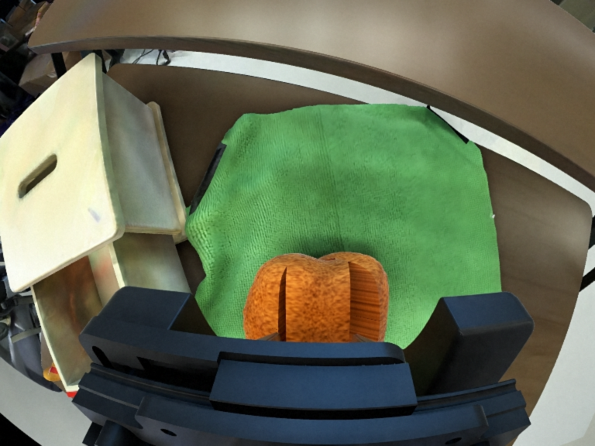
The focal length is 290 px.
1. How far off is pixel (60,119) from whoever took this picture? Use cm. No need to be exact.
About 15 centimetres.
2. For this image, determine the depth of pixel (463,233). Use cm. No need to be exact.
About 23 centimetres.
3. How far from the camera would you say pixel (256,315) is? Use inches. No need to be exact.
About 7 inches.
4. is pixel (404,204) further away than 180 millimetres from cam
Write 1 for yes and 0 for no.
1
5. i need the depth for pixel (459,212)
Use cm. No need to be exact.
About 23 centimetres.
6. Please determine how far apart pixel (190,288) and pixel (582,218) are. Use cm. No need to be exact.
About 44 centimetres.
